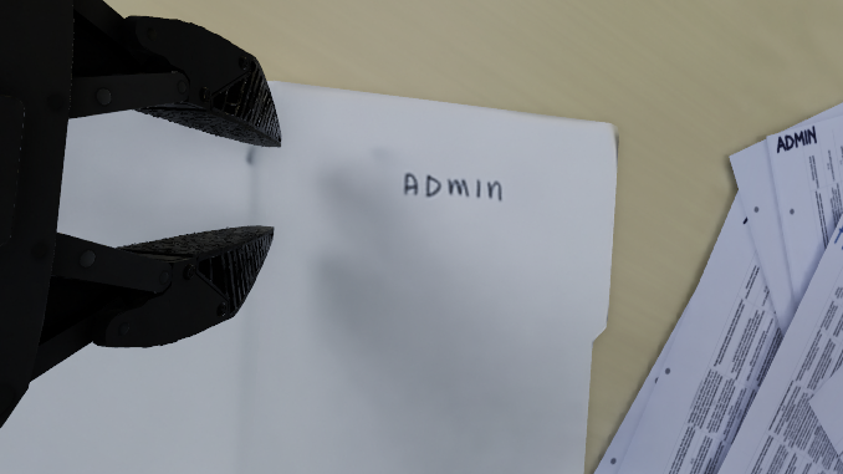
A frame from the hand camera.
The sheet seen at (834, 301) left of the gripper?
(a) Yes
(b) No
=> b
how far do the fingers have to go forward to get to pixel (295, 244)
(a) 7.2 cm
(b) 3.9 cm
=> b
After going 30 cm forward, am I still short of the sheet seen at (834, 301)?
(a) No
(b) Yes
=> a
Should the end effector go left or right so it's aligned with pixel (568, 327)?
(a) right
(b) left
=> a
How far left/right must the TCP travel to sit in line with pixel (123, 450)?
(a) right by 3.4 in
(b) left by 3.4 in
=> b
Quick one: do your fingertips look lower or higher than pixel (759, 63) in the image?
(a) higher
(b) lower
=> b
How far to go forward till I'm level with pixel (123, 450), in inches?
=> 0.7 in
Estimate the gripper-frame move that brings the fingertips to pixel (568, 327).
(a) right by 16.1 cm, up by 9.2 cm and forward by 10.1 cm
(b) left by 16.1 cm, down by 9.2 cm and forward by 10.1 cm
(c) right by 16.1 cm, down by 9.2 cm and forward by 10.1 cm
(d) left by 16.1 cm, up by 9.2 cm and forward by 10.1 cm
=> c
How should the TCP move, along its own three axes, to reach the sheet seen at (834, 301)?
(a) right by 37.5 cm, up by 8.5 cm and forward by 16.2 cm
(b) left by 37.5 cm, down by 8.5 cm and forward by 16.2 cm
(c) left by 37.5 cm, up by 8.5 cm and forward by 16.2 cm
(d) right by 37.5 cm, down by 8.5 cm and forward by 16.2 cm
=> d
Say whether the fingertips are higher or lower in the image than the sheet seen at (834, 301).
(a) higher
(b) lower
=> a
